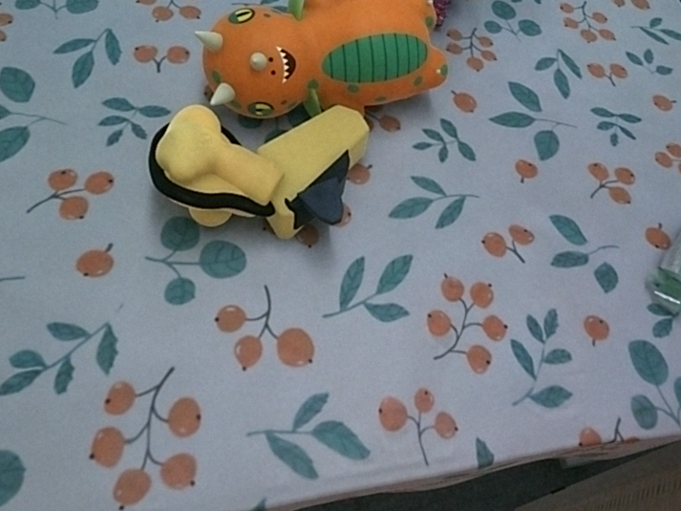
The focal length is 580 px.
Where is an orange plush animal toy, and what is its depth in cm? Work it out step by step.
Pixel: (271, 61)
Opposite edges: (205, 77), (435, 24)
Size in the image = √((435 - 205)² + (77 - 24)²) = 236 px
Real size ≈ 20.6 cm
Distance from the camera = focal length × real size / size in the image = 580 × 20.6 / 236 = 50.6 cm
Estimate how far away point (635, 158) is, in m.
0.599
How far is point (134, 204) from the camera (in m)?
0.461
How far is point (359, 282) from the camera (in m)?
0.461
